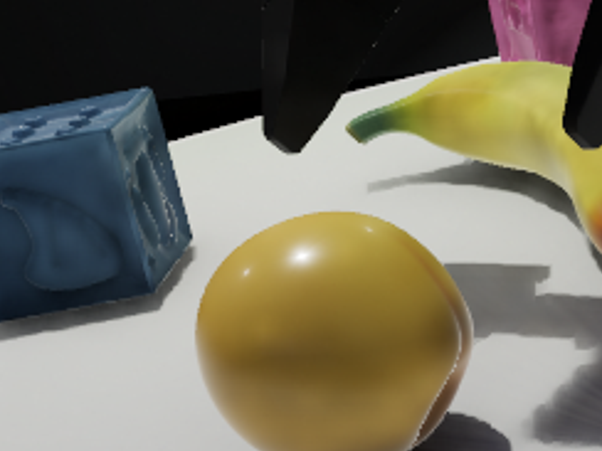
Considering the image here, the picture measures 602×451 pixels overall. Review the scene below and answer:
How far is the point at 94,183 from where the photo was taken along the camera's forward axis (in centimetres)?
55.3

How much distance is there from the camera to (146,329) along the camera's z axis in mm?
530

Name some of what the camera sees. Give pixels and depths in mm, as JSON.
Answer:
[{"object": "blue cube", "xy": [80, 203], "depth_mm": 556}, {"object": "yellow banana", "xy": [474, 109], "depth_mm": 581}, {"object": "yellow orange fruit", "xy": [319, 348], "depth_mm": 363}]

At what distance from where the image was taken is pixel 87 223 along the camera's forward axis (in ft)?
1.824

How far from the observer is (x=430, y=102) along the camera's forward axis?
0.601 m

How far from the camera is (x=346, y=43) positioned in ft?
1.509
